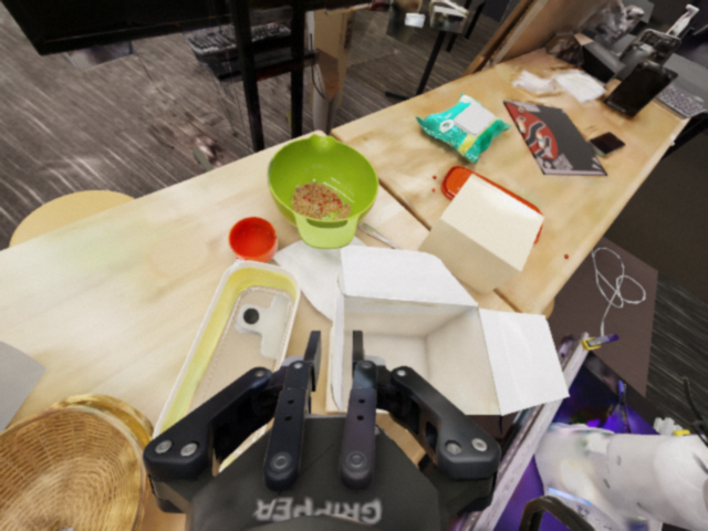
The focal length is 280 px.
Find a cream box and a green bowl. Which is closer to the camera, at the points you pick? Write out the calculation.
Cream box: at (477, 245), depth ≈ 45.0 cm
Green bowl: at (324, 162), depth ≈ 54.6 cm
Depths: 45.0 < 54.6
Closer: cream box
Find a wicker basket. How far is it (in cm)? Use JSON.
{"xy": [118, 454], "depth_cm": 29.6}
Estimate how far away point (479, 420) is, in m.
1.340
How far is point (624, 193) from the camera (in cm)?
76.7
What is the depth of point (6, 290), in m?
0.381
